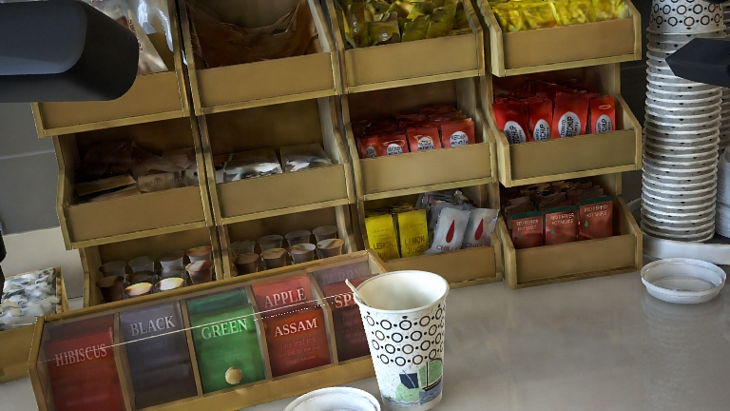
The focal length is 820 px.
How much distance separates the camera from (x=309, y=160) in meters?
0.99

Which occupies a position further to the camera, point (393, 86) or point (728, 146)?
point (728, 146)

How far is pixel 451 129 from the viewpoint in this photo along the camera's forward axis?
38.38 inches

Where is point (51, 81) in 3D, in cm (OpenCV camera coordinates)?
(-11.3, -4.5, 29.6)

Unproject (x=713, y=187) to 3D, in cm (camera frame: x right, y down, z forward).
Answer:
(42.1, -2.1, 99.7)

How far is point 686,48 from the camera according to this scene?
80.2cm

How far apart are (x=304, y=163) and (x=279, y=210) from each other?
0.07 m

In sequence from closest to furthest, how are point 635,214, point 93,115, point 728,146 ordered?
point 93,115 → point 728,146 → point 635,214

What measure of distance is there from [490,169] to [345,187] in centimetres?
17.4

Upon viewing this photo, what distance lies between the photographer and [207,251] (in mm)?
1065

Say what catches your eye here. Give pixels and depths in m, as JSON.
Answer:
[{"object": "paper cup", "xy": [408, 358], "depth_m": 0.742}]

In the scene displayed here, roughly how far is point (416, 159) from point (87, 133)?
418 mm

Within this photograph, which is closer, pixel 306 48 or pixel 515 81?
pixel 306 48

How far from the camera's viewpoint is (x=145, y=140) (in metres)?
1.05

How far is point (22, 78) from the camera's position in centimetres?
29.8

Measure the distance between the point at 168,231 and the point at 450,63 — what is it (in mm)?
368

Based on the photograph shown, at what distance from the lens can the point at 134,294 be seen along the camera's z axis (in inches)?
37.84

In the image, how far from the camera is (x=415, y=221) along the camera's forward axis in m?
1.01
